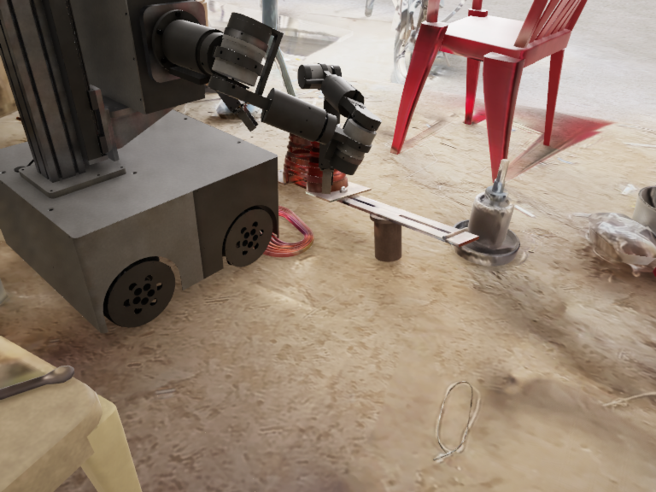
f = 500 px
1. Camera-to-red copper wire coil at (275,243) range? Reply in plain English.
The camera is separated from the red copper wire coil at (275,243) by 1.55 m.
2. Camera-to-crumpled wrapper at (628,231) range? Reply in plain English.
The camera is separated from the crumpled wrapper at (628,231) by 1.56 m.
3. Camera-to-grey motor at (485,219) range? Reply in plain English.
The camera is separated from the grey motor at (485,219) by 1.49 m.
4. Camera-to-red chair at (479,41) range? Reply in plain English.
The camera is separated from the red chair at (479,41) by 1.78 m.
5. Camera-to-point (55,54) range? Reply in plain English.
The camera is separated from point (55,54) by 1.05 m.
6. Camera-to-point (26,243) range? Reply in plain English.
The camera is separated from point (26,243) by 1.27 m.
